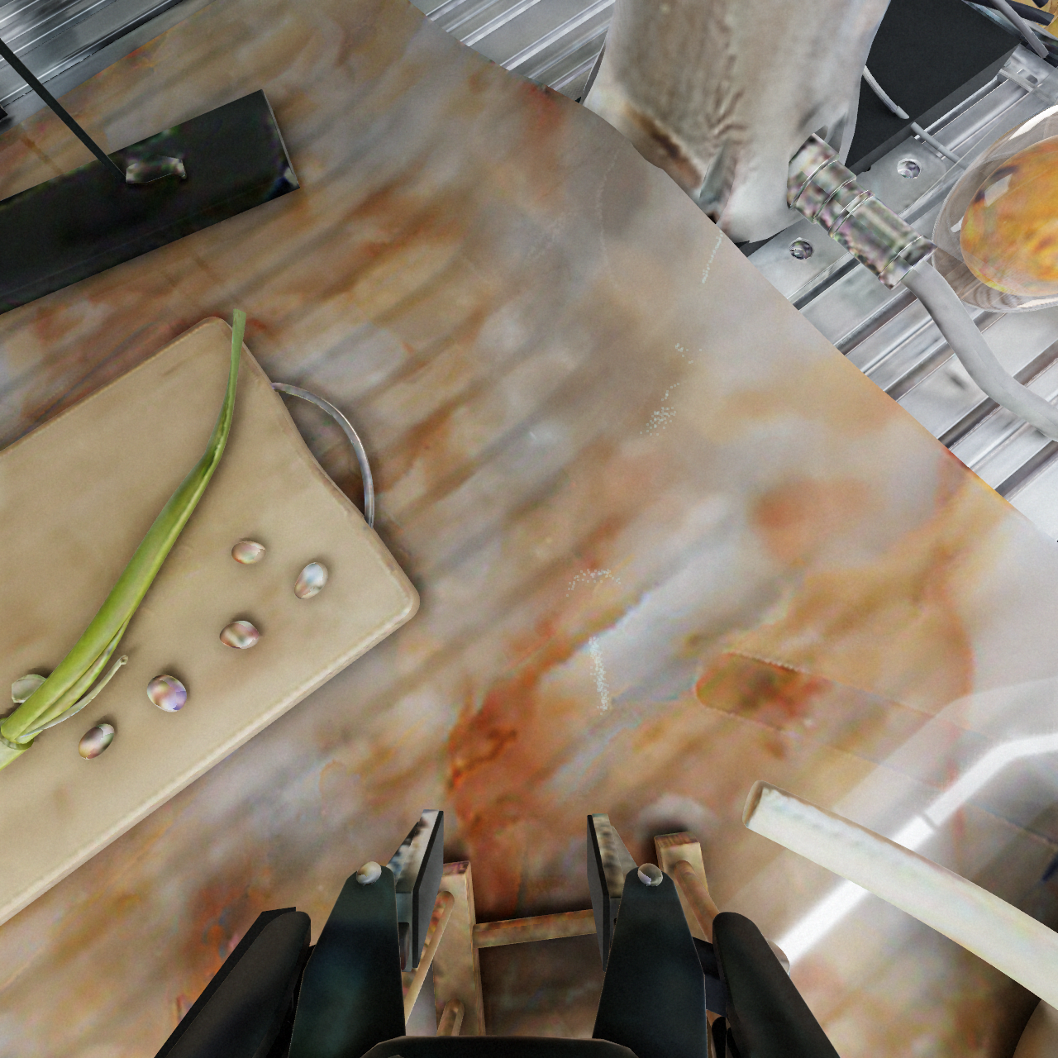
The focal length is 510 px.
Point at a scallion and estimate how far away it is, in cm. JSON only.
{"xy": [20, 732], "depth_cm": 25.8}
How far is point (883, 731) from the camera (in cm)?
26.3
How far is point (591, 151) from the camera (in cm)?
29.1
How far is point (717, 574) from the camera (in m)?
0.285
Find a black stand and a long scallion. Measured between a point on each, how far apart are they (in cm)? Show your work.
Black stand: at (224, 145), depth ~ 35.8 cm
Long scallion: at (841, 836), depth ~ 16.7 cm
Gap in the image plane ~ 48.5 cm
Depth gap = 35.8 - 16.7 = 19.1 cm
Distance = sqrt(gap in the image plane**2 + depth gap**2) = sqrt(48.5**2 + 19.1**2) = 52.1 cm
